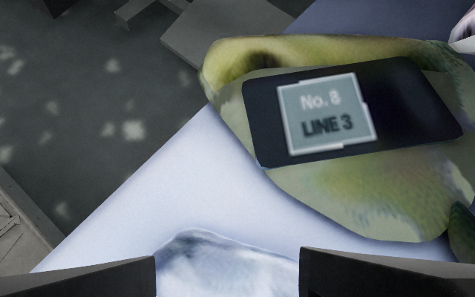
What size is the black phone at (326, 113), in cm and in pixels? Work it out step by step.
Real size ≈ 14.7 cm
Opposite edges: (249, 126), (440, 96)
Apparent size = sqrt((440 - 249)^2 + (126 - 96)^2) = 193 px
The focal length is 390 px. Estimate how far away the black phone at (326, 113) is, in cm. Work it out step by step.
Distance = focal length * real size / apparent size = 390 * 14.7 / 193 = 29.7 cm
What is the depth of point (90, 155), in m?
0.879
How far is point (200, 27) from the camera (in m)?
0.958
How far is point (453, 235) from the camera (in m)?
0.259
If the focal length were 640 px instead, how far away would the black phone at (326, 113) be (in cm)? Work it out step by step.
Distance = focal length * real size / apparent size = 640 * 14.7 / 193 = 48.7 cm
